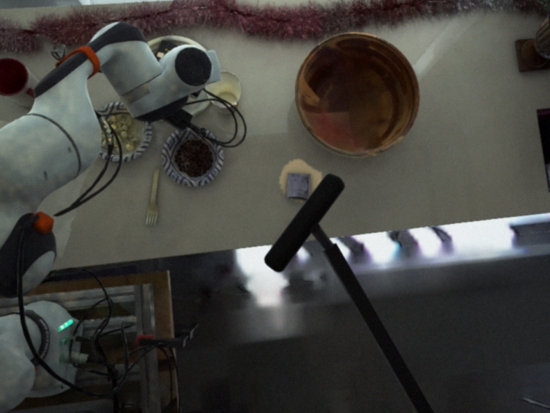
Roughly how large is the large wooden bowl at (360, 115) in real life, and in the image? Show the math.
True span ≈ 29.9 cm
Edge pixels: (337, 34), (376, 154)
Span in the image = sqrt((376 - 337)^2 + (154 - 34)^2) = 126 px
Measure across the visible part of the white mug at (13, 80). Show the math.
True span ≈ 8.5 cm
Edge pixels: (5, 97), (22, 63)
Span in the image = sqrt((22 - 5)^2 + (97 - 63)^2) = 38 px
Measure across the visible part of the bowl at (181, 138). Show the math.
True span ≈ 14.7 cm
Edge pixels: (164, 144), (217, 174)
Span in the image = sqrt((217 - 164)^2 + (174 - 144)^2) = 61 px
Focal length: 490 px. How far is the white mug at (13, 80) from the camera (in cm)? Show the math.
Depth = focal length * true span / span in the image = 490 * 8.5 / 38 = 109.6 cm
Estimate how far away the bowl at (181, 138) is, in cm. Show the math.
Depth = focal length * true span / span in the image = 490 * 14.7 / 61 = 118.1 cm
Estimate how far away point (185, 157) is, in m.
1.244
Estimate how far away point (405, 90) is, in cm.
122.7
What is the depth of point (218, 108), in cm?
119.3
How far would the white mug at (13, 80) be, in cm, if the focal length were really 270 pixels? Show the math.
Depth = focal length * true span / span in the image = 270 * 8.5 / 38 = 60.4 cm
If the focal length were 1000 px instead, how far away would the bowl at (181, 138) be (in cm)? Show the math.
Depth = focal length * true span / span in the image = 1000 * 14.7 / 61 = 241.0 cm
